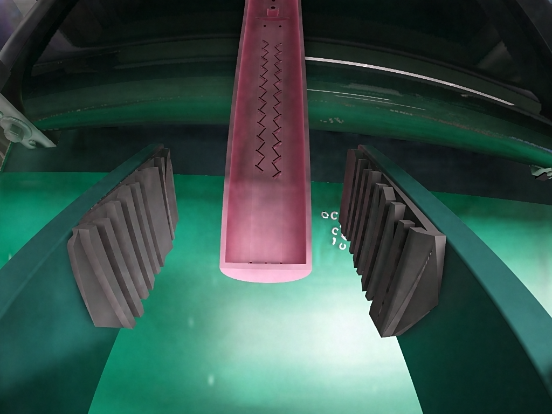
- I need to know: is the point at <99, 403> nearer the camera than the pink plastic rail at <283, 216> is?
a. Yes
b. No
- b. No
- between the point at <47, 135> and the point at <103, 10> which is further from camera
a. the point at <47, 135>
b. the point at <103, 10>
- a. the point at <47, 135>
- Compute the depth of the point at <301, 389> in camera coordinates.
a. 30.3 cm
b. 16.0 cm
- b. 16.0 cm
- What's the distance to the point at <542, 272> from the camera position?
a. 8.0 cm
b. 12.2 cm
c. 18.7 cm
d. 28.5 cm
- c. 18.7 cm
